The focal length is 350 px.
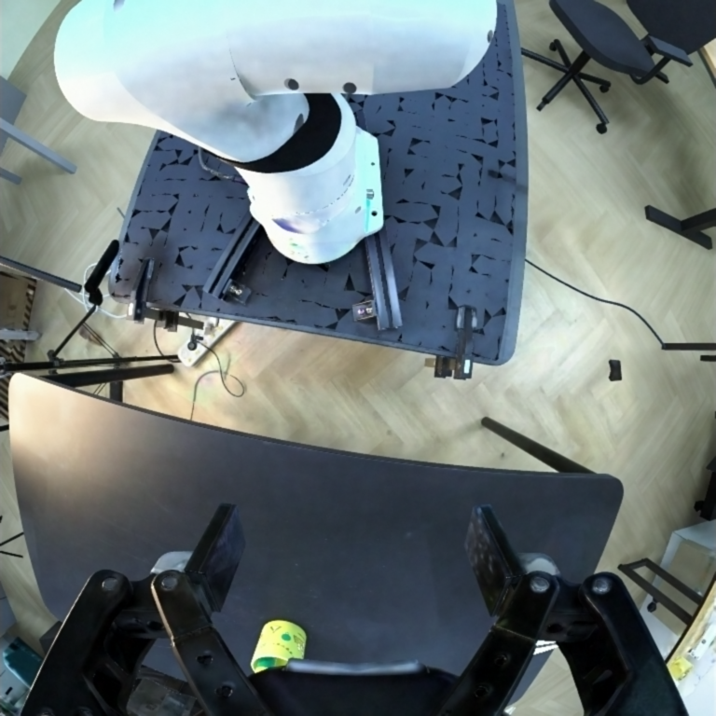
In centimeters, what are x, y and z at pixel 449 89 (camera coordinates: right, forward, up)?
(16.5, 48.7, 48.2)

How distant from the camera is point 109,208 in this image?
3.946 ft

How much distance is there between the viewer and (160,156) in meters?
0.48

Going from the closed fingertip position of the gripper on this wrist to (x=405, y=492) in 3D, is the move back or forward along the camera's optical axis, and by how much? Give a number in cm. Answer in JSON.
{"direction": "forward", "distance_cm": 37.2}

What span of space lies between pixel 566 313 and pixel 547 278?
16.3 cm

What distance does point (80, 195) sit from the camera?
119.7 centimetres

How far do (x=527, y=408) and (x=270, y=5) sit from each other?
1.39 metres

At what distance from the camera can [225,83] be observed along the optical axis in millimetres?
125

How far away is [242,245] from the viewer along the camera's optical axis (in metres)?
0.46

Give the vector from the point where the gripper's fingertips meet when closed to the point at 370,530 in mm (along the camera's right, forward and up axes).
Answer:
(21, 373, -210)

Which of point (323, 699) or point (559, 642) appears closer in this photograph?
point (323, 699)

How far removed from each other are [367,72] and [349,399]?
1.15 metres

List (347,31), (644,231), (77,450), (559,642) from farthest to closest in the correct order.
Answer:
(644,231)
(77,450)
(347,31)
(559,642)

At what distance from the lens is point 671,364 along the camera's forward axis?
124.9 cm

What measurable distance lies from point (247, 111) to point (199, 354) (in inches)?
44.85

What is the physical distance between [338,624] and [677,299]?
1.97 metres

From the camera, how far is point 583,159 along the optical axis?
1219 mm

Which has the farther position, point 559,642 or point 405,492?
point 405,492

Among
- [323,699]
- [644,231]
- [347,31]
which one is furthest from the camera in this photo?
[644,231]

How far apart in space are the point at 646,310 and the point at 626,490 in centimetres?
86.4

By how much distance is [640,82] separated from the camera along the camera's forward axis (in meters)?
0.76

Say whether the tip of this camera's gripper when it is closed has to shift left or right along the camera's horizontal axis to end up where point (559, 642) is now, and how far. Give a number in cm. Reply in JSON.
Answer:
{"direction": "right", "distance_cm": 6.2}

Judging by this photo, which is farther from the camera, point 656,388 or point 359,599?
point 656,388

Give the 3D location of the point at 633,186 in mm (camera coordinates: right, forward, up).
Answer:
(1380, 1224, 857)

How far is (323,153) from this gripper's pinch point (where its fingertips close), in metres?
0.23

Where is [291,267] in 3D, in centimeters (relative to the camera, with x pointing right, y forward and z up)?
(-9.6, 48.9, 13.1)

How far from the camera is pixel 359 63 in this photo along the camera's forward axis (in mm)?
119
